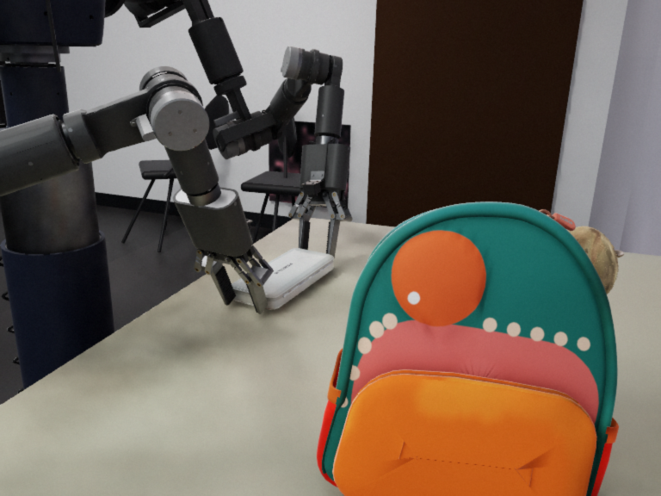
Distance from camera to the surface at <566, 255>: does it exceed 200 mm?
yes
Please identify which of the white box at <303, 274> and the surface at <15, 381> is nearest the camera.
the white box at <303, 274>
What is the distance between the camera and the surface at <48, 36>?
approximately 912 mm
Range to the surface at <514, 443>?
approximately 436 mm
